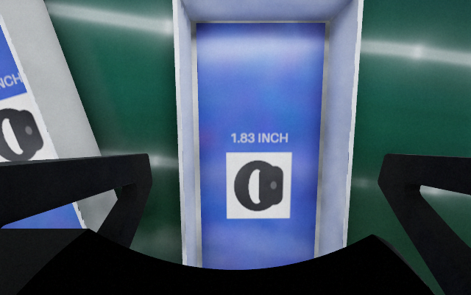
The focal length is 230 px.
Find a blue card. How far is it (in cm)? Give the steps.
Position in the image: (246, 96)
Endpoints: (199, 146), (319, 146)
Size in pixels = 319 - 199 = 120 px
True size ≈ 5.9 cm
Distance from the camera = focal length × true size / size in pixels = 230 × 5.9 / 120 = 11.3 cm
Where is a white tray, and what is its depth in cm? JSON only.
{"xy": [331, 169], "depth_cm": 10.6}
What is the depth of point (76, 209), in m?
0.092
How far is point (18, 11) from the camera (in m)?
0.090
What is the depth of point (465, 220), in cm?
12.3
